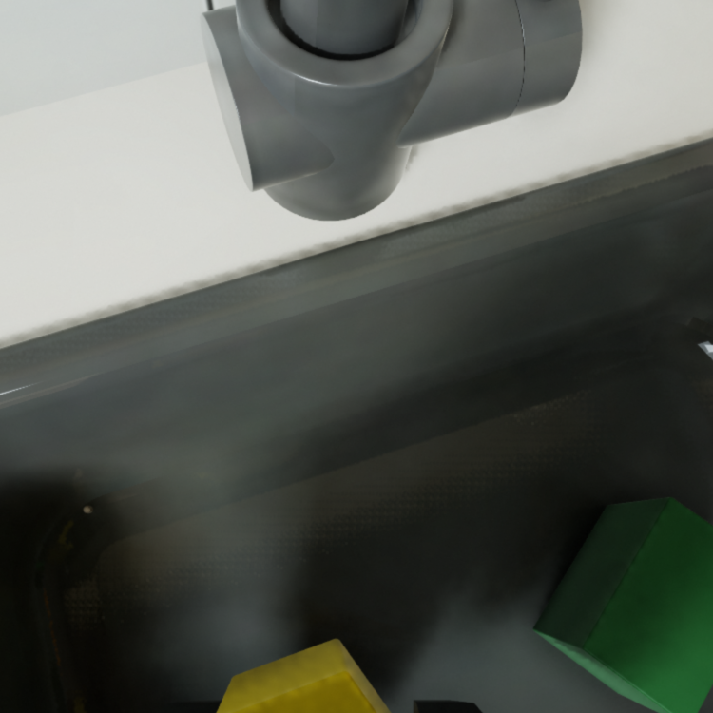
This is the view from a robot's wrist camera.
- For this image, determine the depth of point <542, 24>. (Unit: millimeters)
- Depth: 130 millimeters.
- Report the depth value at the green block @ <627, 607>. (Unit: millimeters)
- That's 171 millimeters.
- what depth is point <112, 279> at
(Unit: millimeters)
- Approximately 156 millimeters.
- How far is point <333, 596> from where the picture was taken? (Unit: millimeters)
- Its depth is about 204 millimeters.
